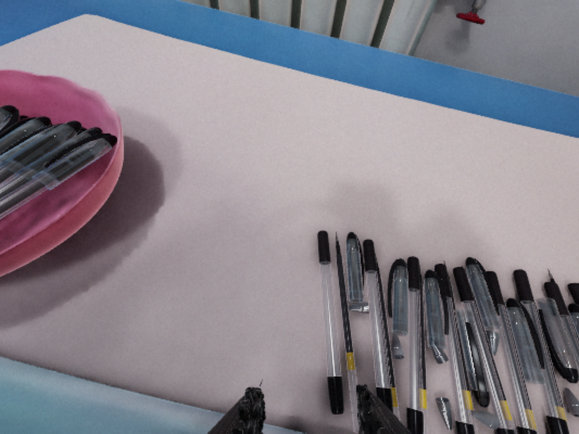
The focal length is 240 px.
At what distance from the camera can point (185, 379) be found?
5.99 inches

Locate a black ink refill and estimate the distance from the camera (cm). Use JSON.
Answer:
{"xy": [423, 367], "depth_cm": 15.3}

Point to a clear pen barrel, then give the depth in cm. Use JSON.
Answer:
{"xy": [323, 235], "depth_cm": 20.0}

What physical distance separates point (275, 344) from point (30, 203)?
0.695ft

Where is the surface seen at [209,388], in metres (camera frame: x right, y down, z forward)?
(-0.048, 0.106, 0.150)

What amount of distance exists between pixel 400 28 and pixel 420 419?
0.58 meters

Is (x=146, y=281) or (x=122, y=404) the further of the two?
(x=146, y=281)

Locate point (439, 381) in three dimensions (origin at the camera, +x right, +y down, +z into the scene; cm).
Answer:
(10.5, 11.5, 15.5)

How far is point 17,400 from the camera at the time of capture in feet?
0.42

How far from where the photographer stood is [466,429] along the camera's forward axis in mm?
133

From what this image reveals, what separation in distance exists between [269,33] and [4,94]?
0.38 m

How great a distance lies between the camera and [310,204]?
0.23 m

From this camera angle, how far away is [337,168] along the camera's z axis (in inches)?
10.19

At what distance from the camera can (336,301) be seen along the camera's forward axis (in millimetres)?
181

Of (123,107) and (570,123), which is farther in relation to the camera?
(570,123)

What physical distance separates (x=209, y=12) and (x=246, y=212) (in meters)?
0.46

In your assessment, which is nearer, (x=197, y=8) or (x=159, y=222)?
(x=159, y=222)

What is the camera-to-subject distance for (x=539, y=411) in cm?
14.6

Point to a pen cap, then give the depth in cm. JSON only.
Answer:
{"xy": [398, 321], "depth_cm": 16.3}

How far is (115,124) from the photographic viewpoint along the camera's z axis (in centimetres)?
20.9
